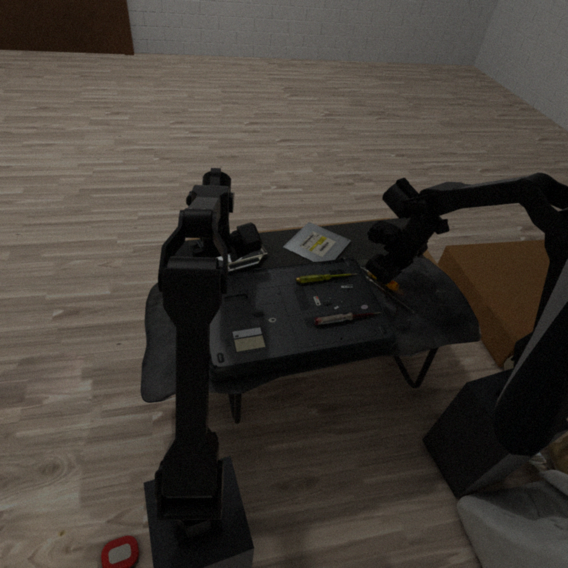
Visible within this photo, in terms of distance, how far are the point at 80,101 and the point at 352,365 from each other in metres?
1.996

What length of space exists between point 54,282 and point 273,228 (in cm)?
75.7

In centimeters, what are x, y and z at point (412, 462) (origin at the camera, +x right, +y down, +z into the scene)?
(30.4, 42.3, 99.3)

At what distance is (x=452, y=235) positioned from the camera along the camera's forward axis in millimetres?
1657

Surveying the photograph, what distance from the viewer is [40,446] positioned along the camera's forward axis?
0.937 metres

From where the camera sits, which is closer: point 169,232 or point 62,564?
point 62,564

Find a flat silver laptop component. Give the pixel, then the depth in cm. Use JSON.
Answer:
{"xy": [327, 248], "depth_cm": 106.8}

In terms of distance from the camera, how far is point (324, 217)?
1659 millimetres

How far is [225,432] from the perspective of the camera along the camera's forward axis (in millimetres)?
1000

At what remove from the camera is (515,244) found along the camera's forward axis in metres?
1.460

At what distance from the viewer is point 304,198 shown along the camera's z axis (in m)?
1.744

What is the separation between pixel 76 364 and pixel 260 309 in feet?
1.857

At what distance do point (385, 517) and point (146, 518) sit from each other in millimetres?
502

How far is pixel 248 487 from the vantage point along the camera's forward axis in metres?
0.918

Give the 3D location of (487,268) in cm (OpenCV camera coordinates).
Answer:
(65.9, -4.9, 135.4)

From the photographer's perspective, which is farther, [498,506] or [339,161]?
[339,161]

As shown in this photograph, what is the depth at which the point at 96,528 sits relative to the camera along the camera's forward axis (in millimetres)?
836

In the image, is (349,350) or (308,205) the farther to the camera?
(308,205)
